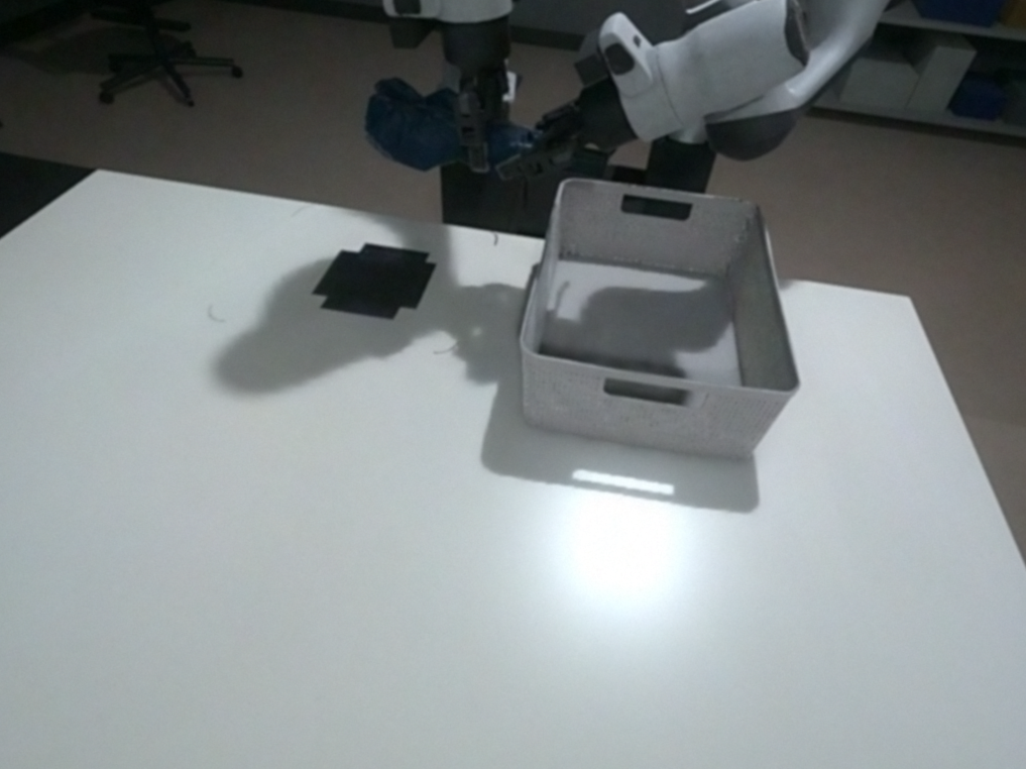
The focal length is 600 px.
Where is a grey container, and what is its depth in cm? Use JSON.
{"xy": [612, 319], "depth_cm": 81.9}
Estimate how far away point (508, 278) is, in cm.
87.6
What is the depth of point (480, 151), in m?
0.692
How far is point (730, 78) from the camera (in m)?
0.577
